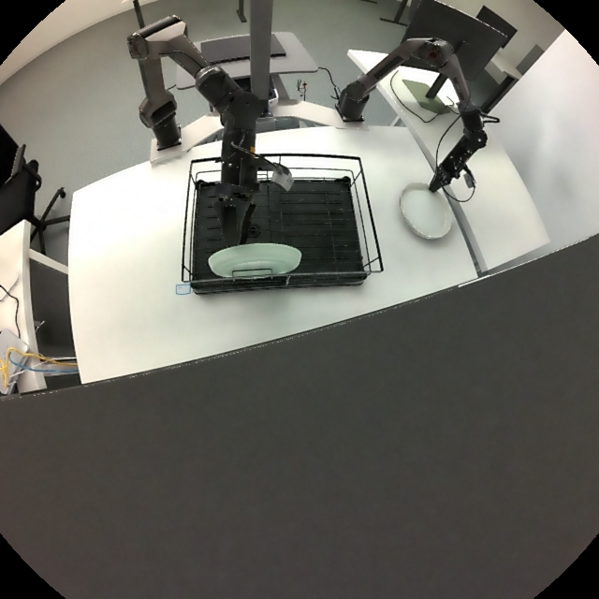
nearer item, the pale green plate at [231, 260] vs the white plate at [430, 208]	The pale green plate
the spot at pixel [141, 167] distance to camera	62.0 centimeters
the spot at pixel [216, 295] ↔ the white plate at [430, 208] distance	65.4 centimeters
